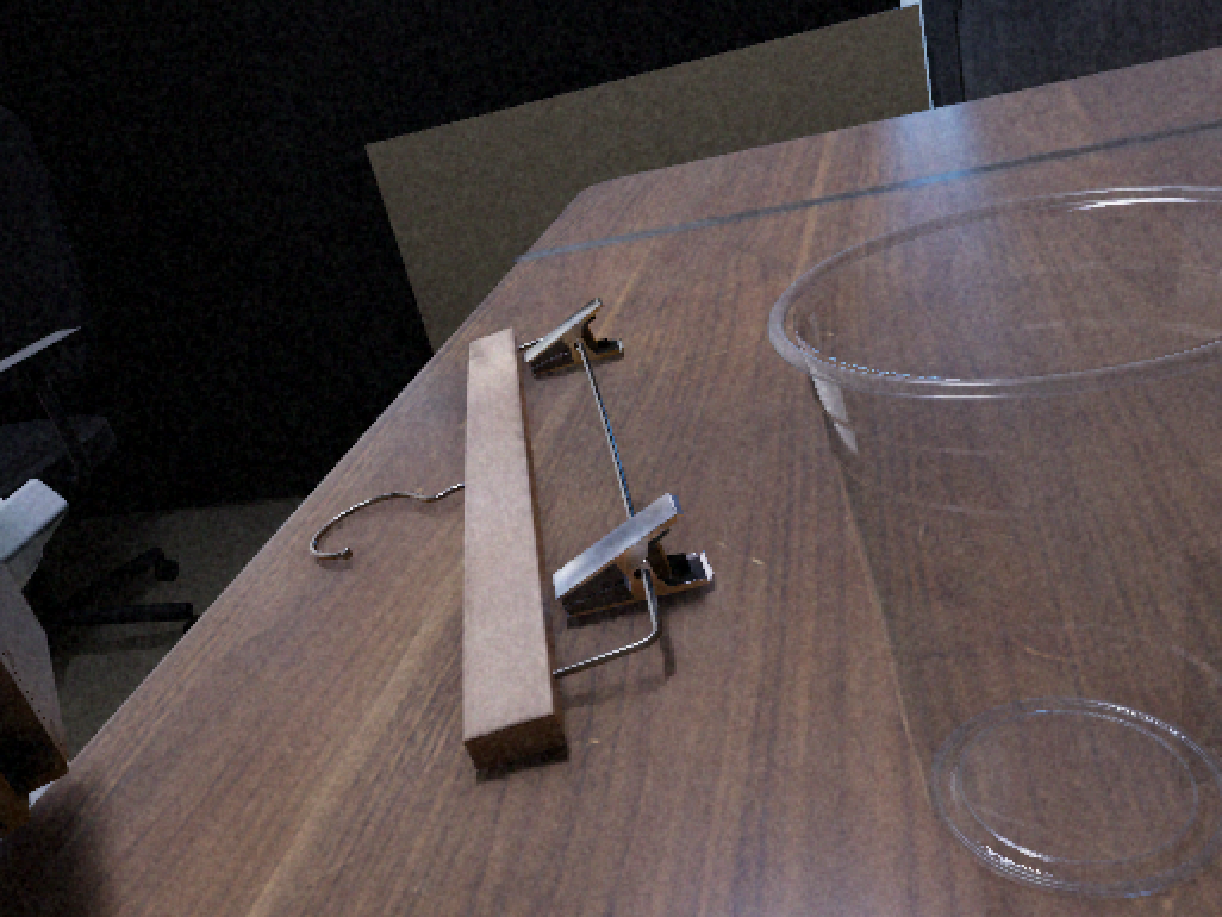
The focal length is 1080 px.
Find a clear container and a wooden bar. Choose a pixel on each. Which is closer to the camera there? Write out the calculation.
Clear container: at (975, 456), depth ≈ 17.1 cm
Wooden bar: at (494, 541), depth ≈ 39.5 cm
Comparison: 17.1 < 39.5
Answer: clear container
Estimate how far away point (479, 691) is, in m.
0.316
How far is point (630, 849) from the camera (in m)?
0.263
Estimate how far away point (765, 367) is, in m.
0.502
